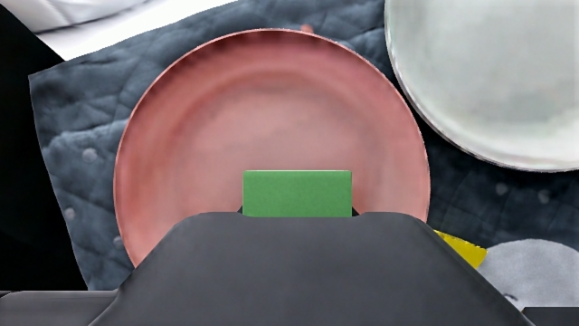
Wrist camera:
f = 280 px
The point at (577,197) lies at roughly 20.5 cm from the camera.
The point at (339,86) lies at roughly 19.6 cm from the camera.
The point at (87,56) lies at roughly 21.1 cm from the camera.
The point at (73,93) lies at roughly 20.9 cm from the camera.
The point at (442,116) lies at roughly 19.5 cm from the camera.
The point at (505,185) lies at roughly 20.6 cm from the camera.
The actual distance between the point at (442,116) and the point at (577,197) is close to 11.8 cm.
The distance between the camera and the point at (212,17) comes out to 20.9 cm.
